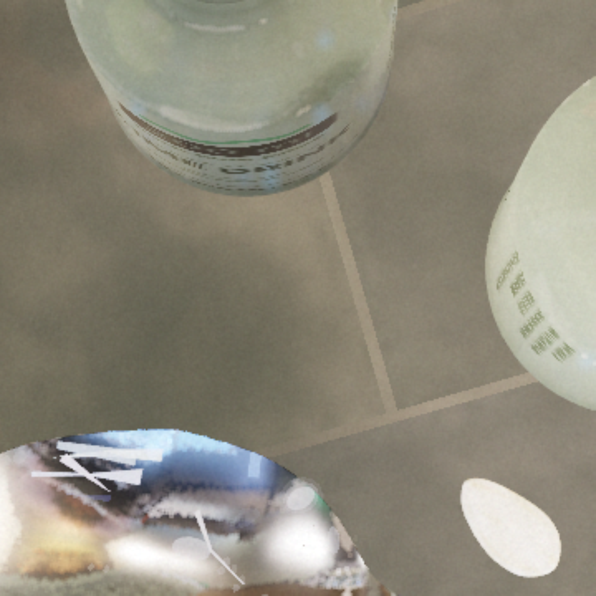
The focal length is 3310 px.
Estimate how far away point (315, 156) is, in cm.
52.5
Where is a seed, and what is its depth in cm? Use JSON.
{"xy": [522, 542], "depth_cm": 55.4}
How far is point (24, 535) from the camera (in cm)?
54.9
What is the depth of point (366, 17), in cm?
46.2
